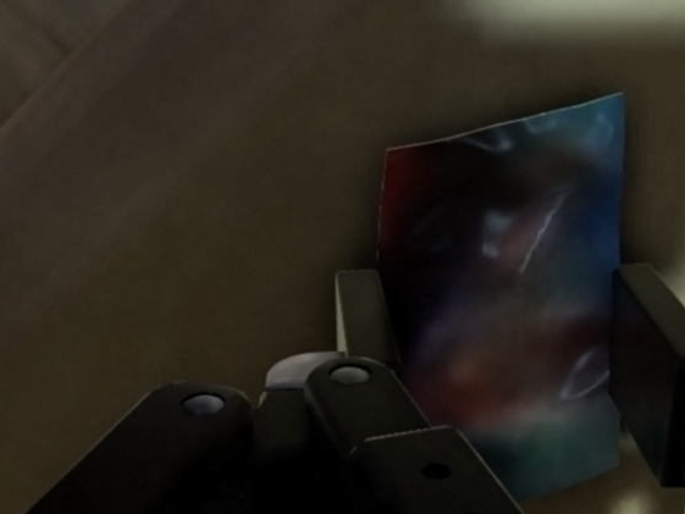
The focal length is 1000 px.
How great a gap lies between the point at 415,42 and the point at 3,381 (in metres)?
0.092

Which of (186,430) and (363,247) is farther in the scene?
(363,247)

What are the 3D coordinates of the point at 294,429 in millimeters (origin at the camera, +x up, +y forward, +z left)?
(-22, 124, 6)

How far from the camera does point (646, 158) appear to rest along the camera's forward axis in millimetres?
170

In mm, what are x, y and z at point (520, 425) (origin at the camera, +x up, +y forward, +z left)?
(-29, 170, -31)

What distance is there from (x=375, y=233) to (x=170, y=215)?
3.5cm

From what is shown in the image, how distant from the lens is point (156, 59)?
0.524ft

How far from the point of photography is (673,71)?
166 millimetres

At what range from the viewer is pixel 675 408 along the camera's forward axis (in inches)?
5.41

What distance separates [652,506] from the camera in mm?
194

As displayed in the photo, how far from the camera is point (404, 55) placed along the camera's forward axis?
162 mm

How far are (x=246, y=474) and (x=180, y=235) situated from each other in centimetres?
6.1

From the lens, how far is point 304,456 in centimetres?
12.0

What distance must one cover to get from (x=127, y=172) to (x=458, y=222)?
0.055 meters

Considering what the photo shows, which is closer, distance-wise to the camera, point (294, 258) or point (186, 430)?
point (186, 430)

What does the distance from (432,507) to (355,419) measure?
25 mm

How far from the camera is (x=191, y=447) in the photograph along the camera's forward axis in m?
0.110

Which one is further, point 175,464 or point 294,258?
point 294,258

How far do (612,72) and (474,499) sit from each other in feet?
0.312

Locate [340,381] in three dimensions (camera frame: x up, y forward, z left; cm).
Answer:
(-1.6, 12.4, 0.0)

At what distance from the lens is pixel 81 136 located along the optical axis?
163 mm
